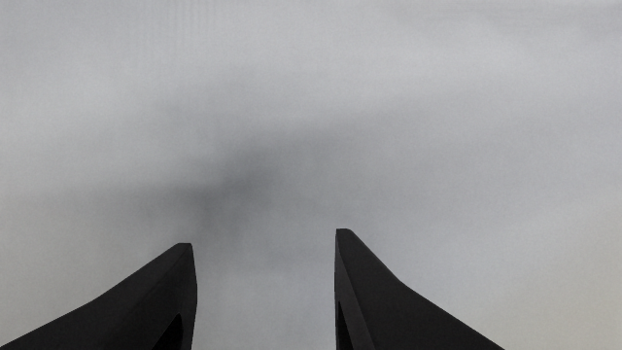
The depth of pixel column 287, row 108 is six inches.
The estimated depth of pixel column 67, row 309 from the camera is nine inches.
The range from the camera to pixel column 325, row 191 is seven inches.
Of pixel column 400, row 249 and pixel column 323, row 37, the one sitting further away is pixel column 400, row 249.
